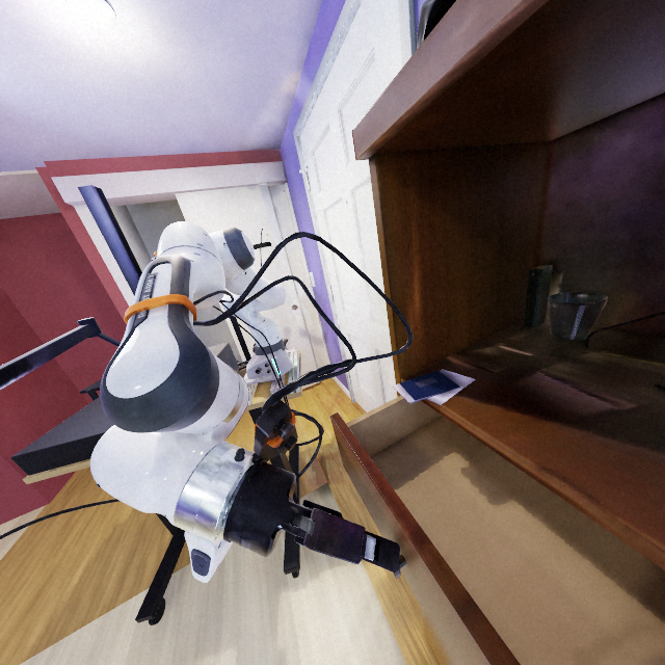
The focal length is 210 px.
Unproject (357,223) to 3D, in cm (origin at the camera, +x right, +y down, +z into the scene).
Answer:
(12.8, -54.7, 107.8)

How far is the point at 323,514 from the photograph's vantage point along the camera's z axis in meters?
0.195

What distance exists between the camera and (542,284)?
437mm

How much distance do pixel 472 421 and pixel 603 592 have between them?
178 millimetres

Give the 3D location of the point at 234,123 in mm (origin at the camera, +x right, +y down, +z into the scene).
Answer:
(-605, -1289, 1317)

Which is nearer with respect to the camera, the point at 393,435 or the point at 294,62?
the point at 393,435

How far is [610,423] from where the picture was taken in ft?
0.794

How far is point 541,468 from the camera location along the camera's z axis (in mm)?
215

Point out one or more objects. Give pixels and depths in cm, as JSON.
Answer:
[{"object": "dark case", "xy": [542, 288], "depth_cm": 44.1}, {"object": "small blue booklet", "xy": [439, 392], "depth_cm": 33.9}, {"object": "drinking glass", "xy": [578, 310], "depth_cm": 37.0}]

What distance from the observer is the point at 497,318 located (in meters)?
0.468

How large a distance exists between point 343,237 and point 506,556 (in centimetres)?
131.1

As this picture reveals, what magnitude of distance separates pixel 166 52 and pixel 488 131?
4.422 feet

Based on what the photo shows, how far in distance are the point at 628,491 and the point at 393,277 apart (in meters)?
0.314

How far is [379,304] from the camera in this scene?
1145 mm

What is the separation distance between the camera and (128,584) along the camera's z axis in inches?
43.21

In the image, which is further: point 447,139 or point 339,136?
point 339,136

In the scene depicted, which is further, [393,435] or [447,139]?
[393,435]

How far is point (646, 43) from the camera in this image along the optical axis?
17.9cm
